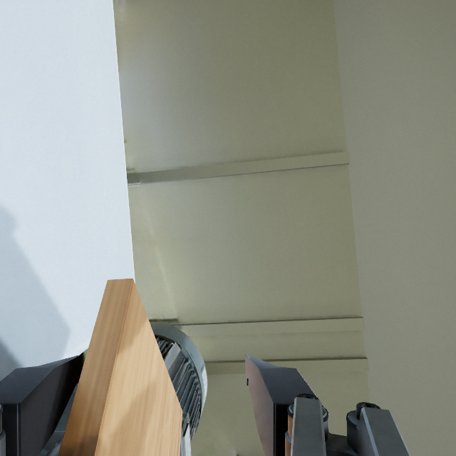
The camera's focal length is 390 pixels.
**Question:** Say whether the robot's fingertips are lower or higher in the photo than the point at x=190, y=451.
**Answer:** higher

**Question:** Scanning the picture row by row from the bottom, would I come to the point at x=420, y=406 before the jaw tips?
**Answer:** yes

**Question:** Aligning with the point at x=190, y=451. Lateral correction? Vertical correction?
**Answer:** 12 millimeters right, 178 millimeters down

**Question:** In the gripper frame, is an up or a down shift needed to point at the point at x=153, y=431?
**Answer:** down

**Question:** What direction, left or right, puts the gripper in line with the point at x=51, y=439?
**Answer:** left

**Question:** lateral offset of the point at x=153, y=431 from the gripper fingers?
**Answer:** 5 millimeters left

